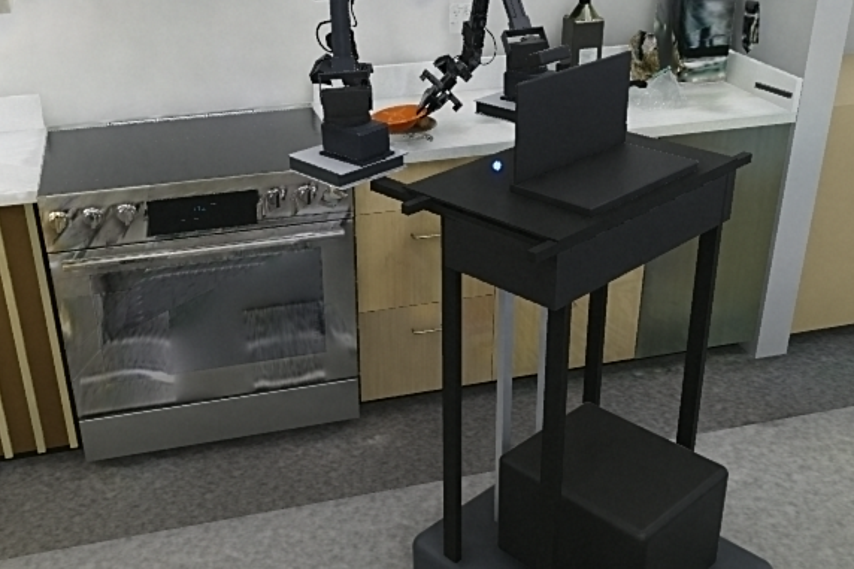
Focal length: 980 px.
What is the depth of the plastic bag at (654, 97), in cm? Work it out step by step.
Actual span ~ 14.3 cm
Opposite edges: (637, 107), (679, 85)
Span in the image = sqrt((679 - 637)**2 + (107 - 85)**2) = 47 px
Depth = focal length * actual span / span in the image = 980 * 14.3 / 47 = 298.2 cm
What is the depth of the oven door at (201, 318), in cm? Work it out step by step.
Actual span ~ 80.3 cm
Opposite edges: (62, 335), (355, 301)
Span in the image = sqrt((355 - 62)**2 + (335 - 301)**2) = 295 px
Depth = focal length * actual span / span in the image = 980 * 80.3 / 295 = 266.8 cm
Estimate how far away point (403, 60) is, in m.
3.172
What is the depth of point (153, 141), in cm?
281.6
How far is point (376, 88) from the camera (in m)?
3.169
